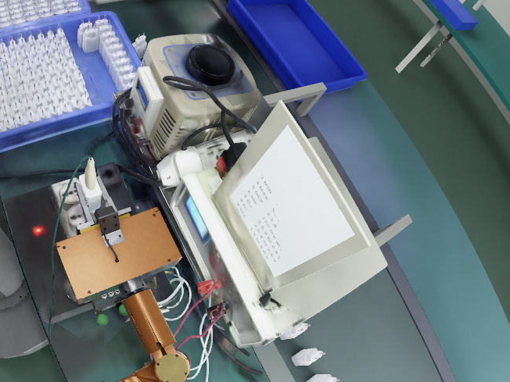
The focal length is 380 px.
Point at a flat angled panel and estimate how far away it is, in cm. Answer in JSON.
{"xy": [302, 229], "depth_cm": 42.6}
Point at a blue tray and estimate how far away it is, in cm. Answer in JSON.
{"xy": [274, 28], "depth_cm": 127.0}
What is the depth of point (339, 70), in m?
1.265
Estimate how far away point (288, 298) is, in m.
0.562
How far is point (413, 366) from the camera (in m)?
0.820
